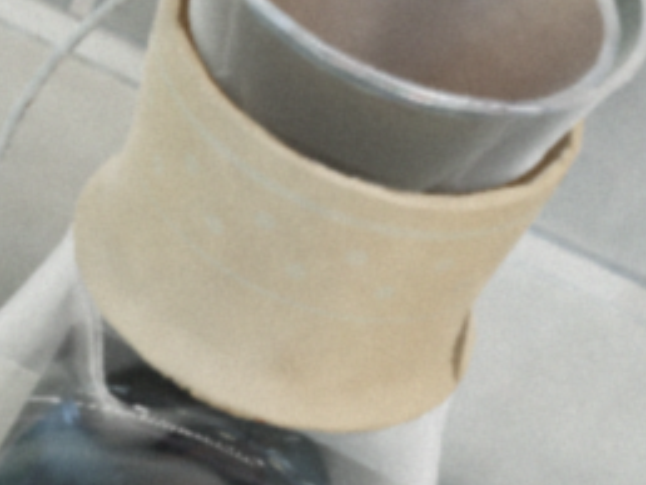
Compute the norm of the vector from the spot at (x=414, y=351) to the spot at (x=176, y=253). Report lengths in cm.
6.0cm
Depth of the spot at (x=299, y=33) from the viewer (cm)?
106.0cm
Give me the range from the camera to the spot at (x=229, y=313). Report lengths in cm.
111.7cm
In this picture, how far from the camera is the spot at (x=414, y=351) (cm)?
113.2cm
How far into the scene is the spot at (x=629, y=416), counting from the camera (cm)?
128.0cm
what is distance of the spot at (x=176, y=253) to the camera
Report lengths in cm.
111.8cm
